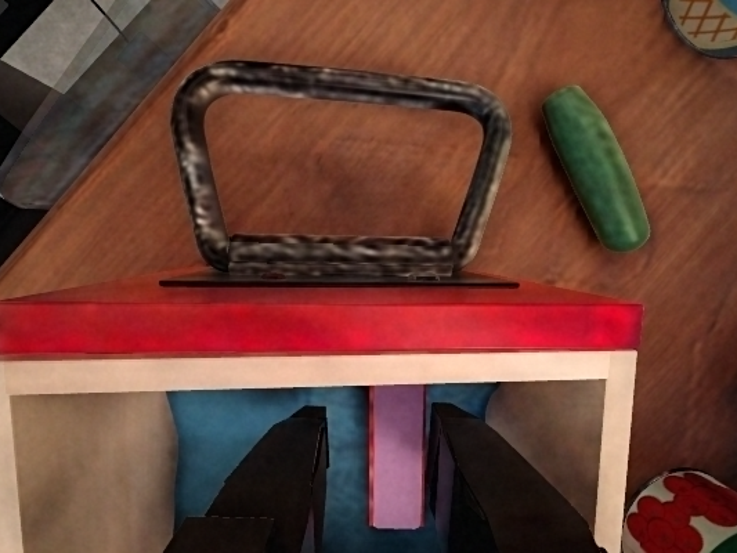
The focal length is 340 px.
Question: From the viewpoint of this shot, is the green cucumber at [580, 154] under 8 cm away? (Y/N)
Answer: N

